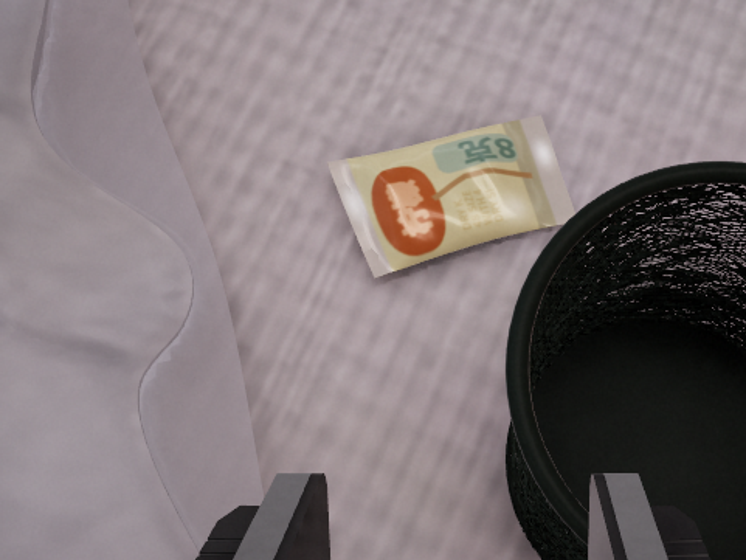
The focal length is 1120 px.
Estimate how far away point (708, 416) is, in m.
0.310
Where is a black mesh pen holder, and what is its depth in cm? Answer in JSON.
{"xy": [678, 430], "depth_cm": 30.9}
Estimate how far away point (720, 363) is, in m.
0.316
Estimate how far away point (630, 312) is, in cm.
31.1
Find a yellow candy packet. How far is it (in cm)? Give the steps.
Location: (442, 185)
Edges: (350, 220), (556, 161)
Size in the image = sqrt((556 - 350)^2 + (220 - 161)^2) = 214 px
True size: about 6.4 cm
Distance = focal length * true size / size in the image = 1120 * 6.4 / 214 = 33.5 cm
